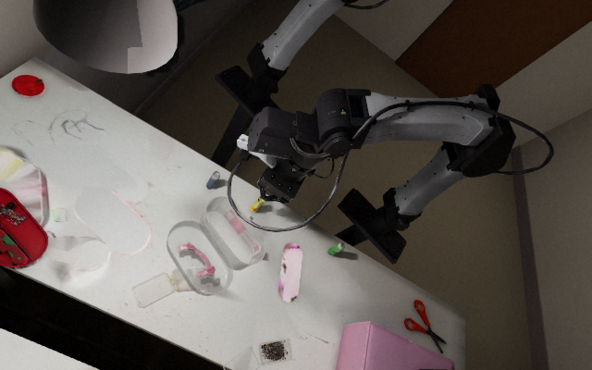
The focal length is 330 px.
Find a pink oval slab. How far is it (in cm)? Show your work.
Position in the image: (289, 278)
Edge pixels: (287, 302), (293, 242)
Size in the image = sqrt((293 - 287)^2 + (302 - 242)^2) = 60 px
True size: about 13.1 cm
Depth = focal length * true size / size in the image = 330 * 13.1 / 60 = 72.0 cm
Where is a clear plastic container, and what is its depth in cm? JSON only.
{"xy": [218, 245], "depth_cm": 60.5}
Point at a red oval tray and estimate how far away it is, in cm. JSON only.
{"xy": [24, 233], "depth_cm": 52.5}
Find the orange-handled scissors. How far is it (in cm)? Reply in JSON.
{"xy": [423, 311], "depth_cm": 82.9}
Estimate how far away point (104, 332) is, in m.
1.155
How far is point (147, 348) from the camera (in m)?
1.194
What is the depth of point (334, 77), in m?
2.431
